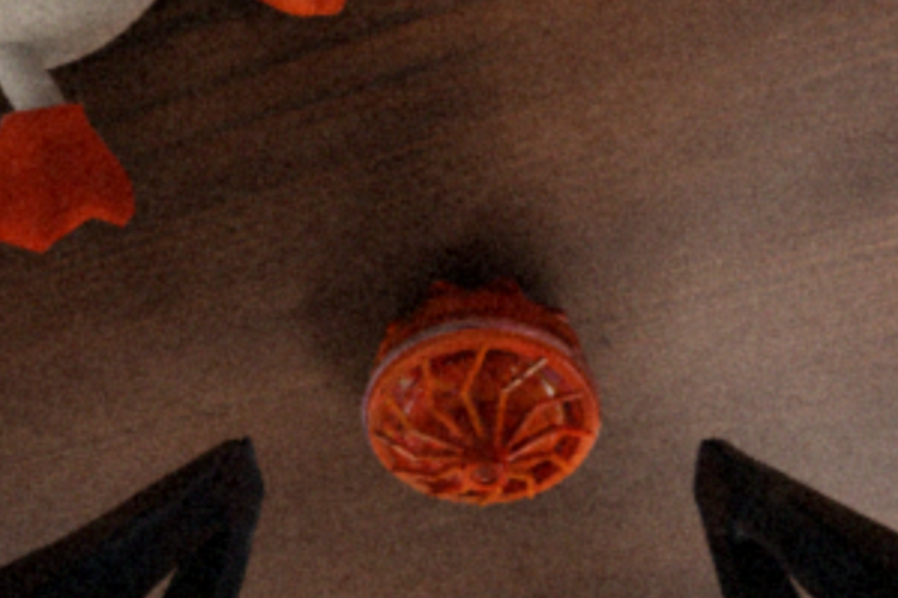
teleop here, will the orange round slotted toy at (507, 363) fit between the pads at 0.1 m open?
yes
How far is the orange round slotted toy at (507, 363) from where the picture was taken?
0.098 m
